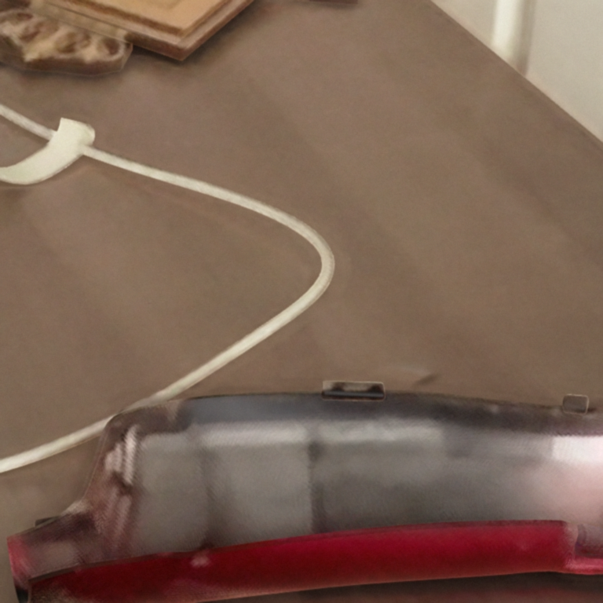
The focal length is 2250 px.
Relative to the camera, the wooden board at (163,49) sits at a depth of 71.0 centimetres.
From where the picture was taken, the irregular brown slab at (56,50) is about 71.1 centimetres away.
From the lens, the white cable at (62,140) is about 65.9 centimetres away.
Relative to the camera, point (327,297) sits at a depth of 61.0 centimetres.
